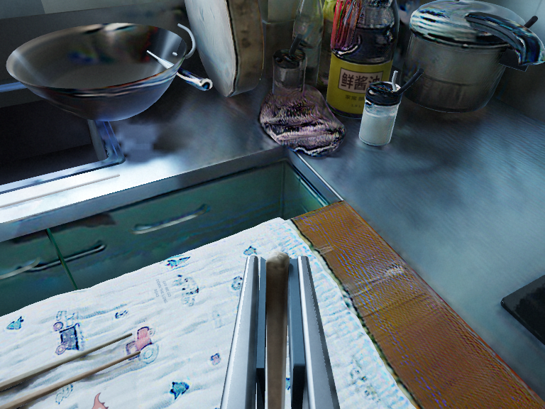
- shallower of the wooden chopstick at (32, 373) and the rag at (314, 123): The wooden chopstick
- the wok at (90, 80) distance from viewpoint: 0.864 metres
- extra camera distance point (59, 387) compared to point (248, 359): 0.293 metres
